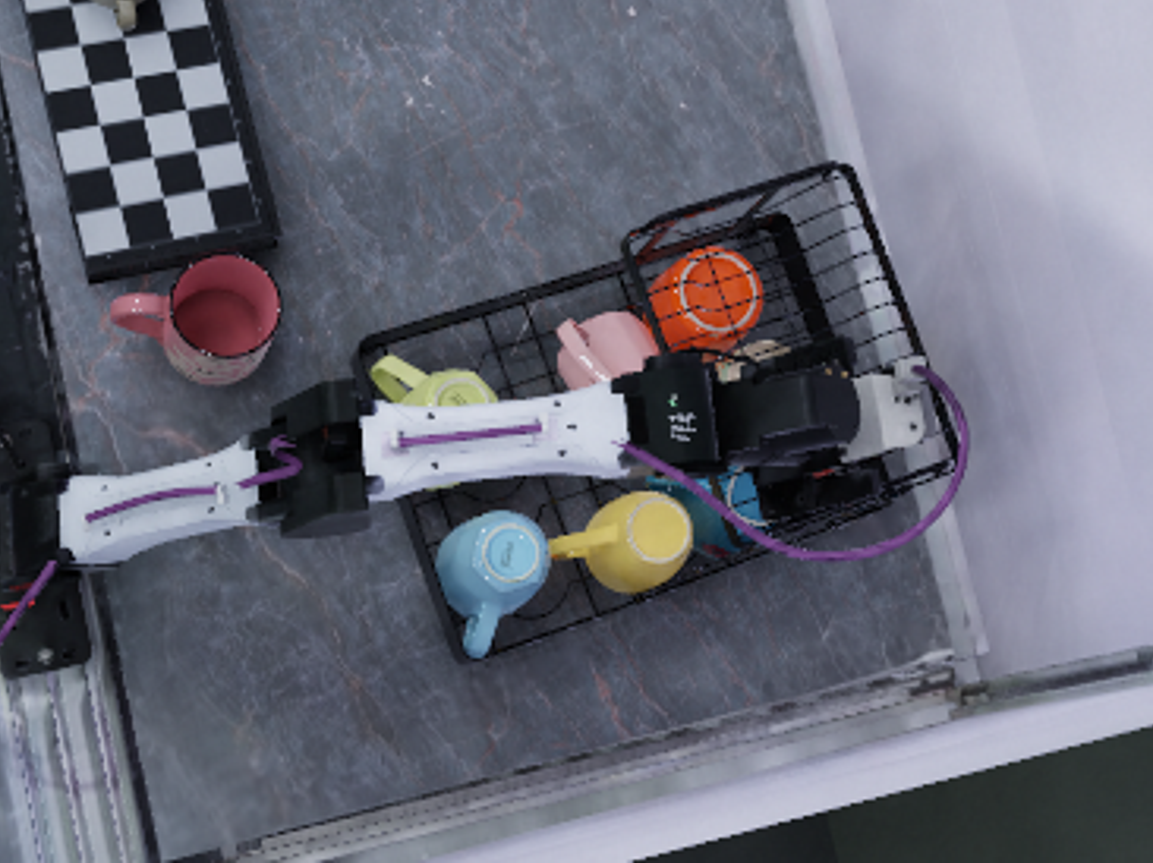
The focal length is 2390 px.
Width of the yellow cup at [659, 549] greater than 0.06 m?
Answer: yes
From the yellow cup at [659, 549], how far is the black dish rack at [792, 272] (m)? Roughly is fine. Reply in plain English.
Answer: About 0.3 m apart.
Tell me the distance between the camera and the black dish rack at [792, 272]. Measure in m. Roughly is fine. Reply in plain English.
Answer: Depth: 2.1 m.
